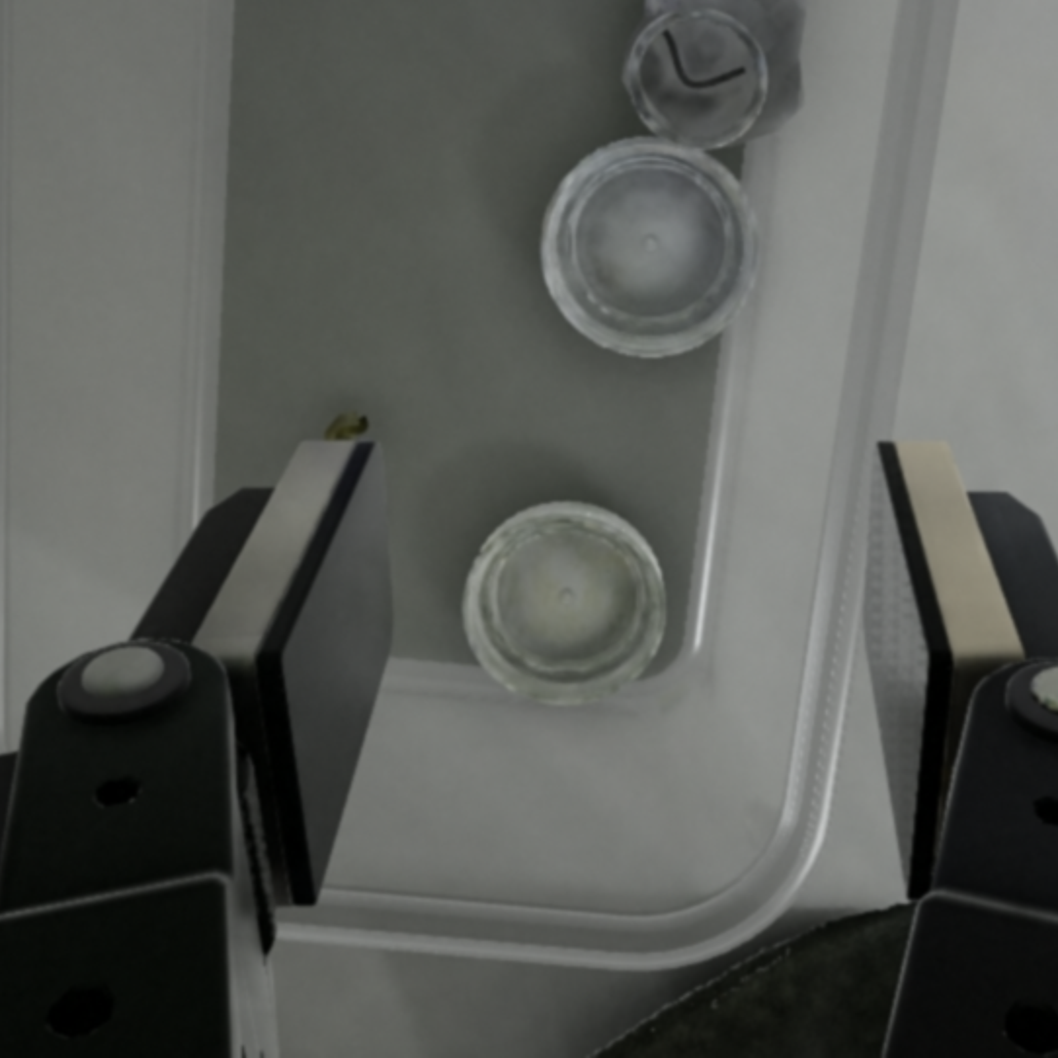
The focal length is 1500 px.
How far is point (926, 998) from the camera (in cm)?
6.6
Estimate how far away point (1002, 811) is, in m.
0.084
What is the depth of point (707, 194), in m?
0.228
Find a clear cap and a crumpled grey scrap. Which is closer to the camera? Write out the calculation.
Clear cap: pixel (570, 570), depth ≈ 24.2 cm
Crumpled grey scrap: pixel (734, 51), depth ≈ 21.3 cm
Compare the depths: 21.3 < 24.2
Closer: crumpled grey scrap
